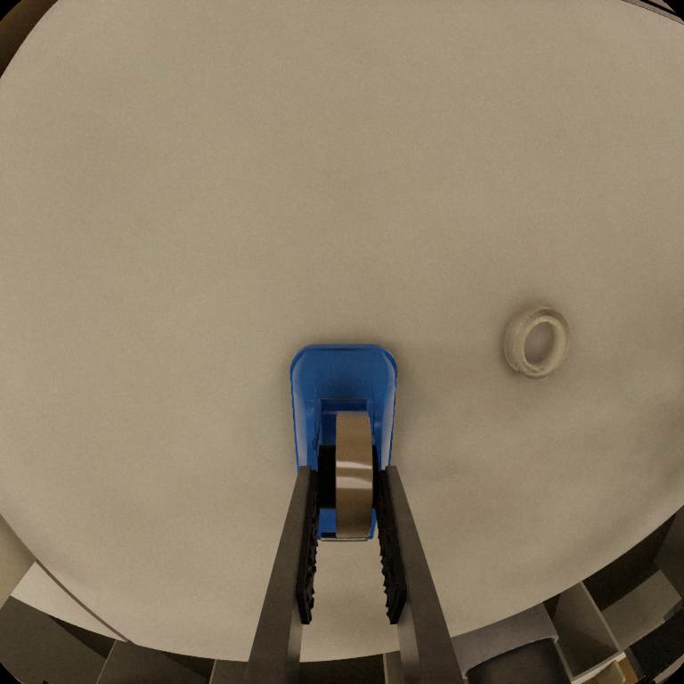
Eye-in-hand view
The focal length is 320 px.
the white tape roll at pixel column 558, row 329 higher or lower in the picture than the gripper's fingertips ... Higher.
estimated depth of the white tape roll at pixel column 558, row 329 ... 15.4 centimeters.
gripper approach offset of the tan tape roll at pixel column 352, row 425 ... 0.6 centimeters.
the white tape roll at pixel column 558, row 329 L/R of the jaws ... Right.
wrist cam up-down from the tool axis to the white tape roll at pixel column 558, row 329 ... Up 5.0 centimeters.
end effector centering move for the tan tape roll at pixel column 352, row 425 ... Right 0.1 centimeters and up 2.6 centimeters.
